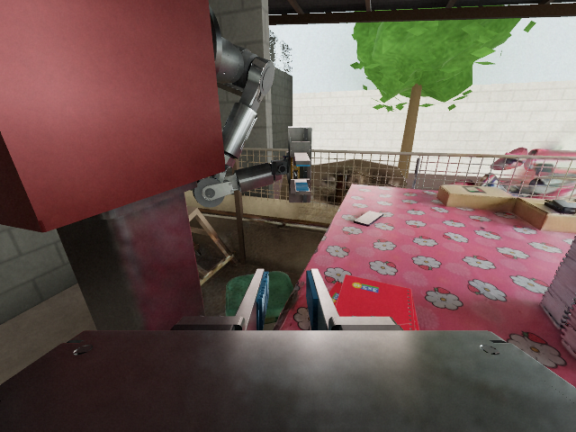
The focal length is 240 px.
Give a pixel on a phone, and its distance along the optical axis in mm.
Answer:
[369, 219], 1044 mm

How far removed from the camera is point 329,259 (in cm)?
76.0

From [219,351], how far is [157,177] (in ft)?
0.859

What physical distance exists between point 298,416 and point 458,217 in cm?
128.5

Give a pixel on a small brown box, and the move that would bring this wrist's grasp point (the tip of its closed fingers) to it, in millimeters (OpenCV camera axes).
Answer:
[540, 220], offset (1004, -35, 772)

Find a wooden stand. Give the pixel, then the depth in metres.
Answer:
[211, 232], 1.973 metres

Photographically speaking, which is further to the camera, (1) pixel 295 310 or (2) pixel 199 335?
(1) pixel 295 310

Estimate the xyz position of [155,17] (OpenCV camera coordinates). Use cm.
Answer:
(-14.2, -21.3, 25.6)

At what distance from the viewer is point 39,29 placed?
0.171 meters

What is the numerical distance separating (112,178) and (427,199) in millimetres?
1454

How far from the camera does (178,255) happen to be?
0.364 meters

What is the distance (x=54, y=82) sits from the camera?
0.597 ft

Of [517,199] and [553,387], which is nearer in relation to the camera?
[553,387]

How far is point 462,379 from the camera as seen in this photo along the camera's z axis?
0.202ft

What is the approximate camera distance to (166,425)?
0.049m

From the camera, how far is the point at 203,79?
338 mm

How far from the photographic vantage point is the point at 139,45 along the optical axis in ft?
0.798

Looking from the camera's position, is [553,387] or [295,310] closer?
[553,387]

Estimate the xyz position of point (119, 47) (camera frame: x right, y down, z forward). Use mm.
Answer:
(-158, -158, 224)

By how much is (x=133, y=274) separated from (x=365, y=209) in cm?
107.0
